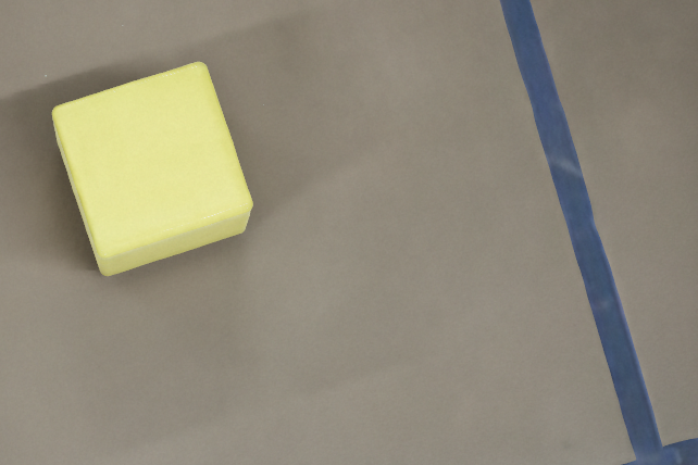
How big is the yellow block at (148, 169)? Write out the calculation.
True span ~ 5.1 cm
Opposite edges: (74, 194), (232, 142)
Apparent span = sqrt((232 - 74)**2 + (194 - 142)**2) = 166 px
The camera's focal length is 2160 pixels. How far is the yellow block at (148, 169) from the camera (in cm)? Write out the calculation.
Depth = focal length * true span / apparent span = 2160 * 5.1 / 166 = 66.4 cm
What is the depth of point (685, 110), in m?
0.719
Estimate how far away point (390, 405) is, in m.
0.700
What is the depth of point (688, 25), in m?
0.722
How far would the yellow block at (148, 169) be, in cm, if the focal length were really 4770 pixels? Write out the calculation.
Depth = focal length * true span / apparent span = 4770 * 5.1 / 166 = 146.5 cm
